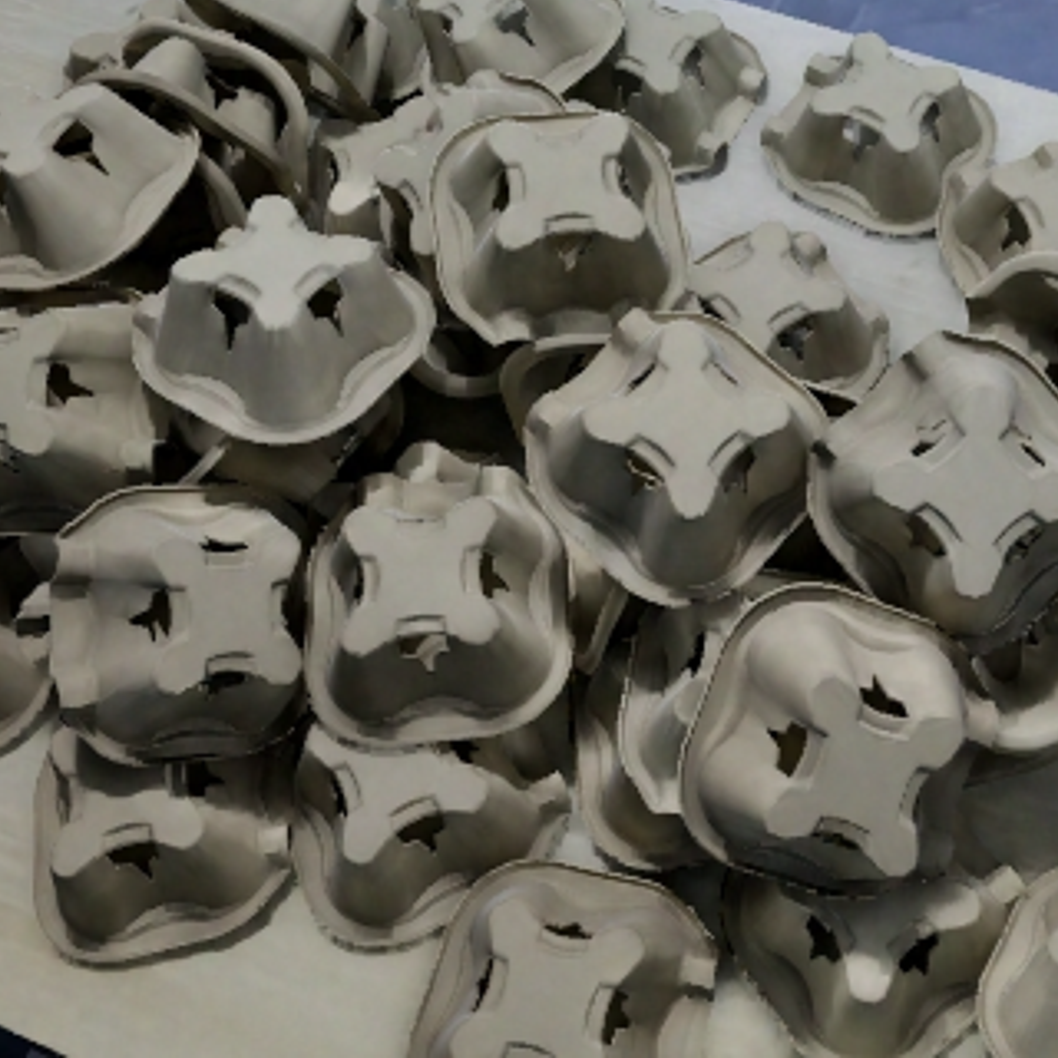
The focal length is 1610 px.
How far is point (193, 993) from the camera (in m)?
0.641
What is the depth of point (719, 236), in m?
0.824
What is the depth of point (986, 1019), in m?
0.602
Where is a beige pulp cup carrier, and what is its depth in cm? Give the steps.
Location: (41, 246)
Opposite edges: (62, 96), (62, 287)
Apparent size = 287 - 96 = 191 px
Physical size ~ 8.3 cm
Distance = focal length * physical size / apparent size = 1610 * 8.3 / 191 = 70.0 cm
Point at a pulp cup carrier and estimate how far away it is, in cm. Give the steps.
Location: (656, 547)
Opposite edges: (588, 552), (763, 354)
Apparent size = sqrt((763 - 588)**2 + (552 - 354)**2) = 264 px
Physical size ~ 10.8 cm
Distance = focal length * physical size / apparent size = 1610 * 10.8 / 264 = 65.9 cm
